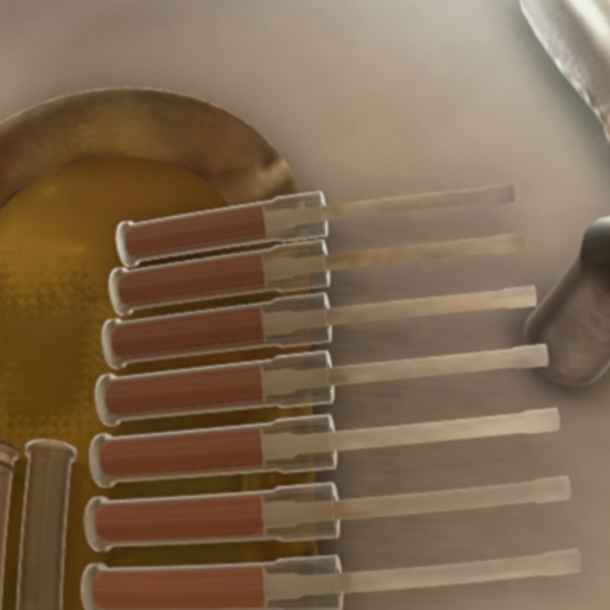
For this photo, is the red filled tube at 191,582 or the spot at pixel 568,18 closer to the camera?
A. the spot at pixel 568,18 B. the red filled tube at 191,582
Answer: B
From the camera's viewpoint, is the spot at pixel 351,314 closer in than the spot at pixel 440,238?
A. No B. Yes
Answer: B
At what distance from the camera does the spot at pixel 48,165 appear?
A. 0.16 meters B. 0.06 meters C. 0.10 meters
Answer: A
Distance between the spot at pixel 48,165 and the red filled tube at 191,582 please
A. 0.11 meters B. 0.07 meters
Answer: A
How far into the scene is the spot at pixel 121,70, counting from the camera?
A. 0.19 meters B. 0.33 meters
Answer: A
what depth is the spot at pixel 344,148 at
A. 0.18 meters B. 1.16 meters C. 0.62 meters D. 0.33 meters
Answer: A
